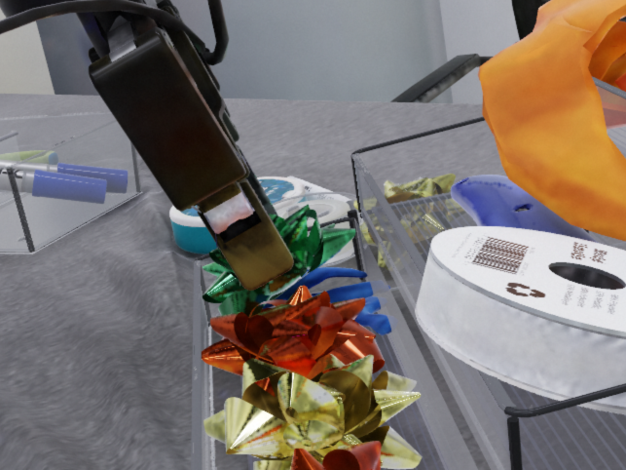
Let me check the distance from the ribbon spool at [543, 287] to the surface at [147, 350].
(A) 13 centimetres
(B) 9 centimetres
(C) 18 centimetres
(D) 25 centimetres
=> (D)
depth from camera for the ribbon spool at [543, 287]
(A) 15 centimetres
(B) 25 centimetres
=> (B)
Please tell me the depth of the surface at [443, 50] as seen from the camera.
(A) 232 centimetres
(B) 147 centimetres
=> (A)
how far is it the surface at [318, 276] to the surface at [130, 342]
(A) 9 centimetres
(B) 6 centimetres
(C) 4 centimetres
(D) 14 centimetres
=> (A)
